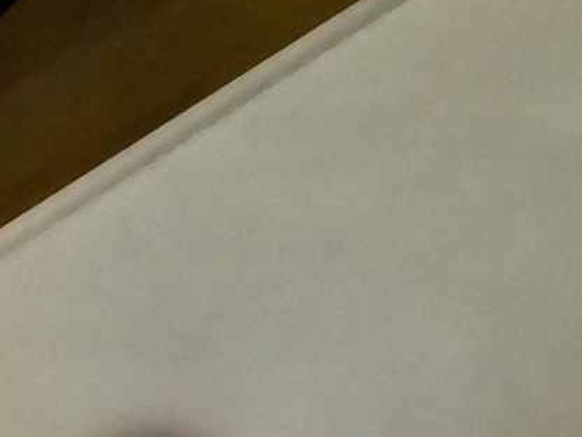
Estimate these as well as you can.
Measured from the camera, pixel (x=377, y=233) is 37.1 centimetres away.
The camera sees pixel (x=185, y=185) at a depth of 37.5 centimetres.
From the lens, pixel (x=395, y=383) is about 36.5 centimetres away.
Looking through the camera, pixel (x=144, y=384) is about 36.8 centimetres away.
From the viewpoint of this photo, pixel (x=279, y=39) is 101.4 centimetres away.
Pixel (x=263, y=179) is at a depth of 37.4 centimetres.
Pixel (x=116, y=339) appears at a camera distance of 37.0 centimetres.
